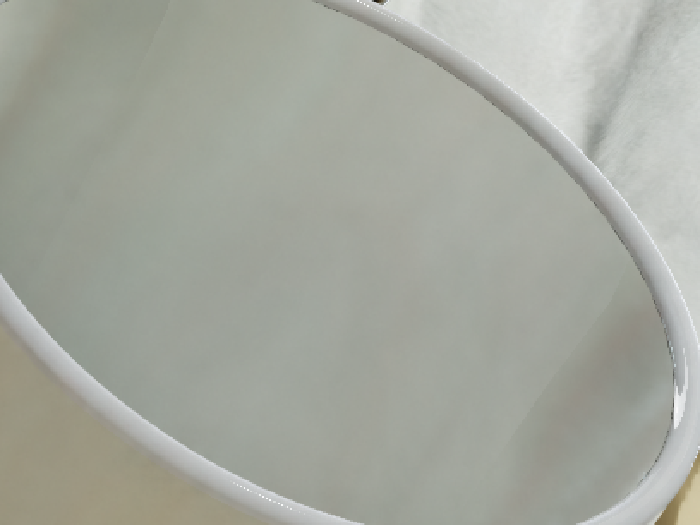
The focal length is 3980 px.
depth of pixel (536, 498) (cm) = 44.0
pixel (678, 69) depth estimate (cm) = 65.8
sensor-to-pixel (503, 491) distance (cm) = 44.7
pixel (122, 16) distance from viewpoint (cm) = 43.7
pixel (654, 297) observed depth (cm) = 43.0
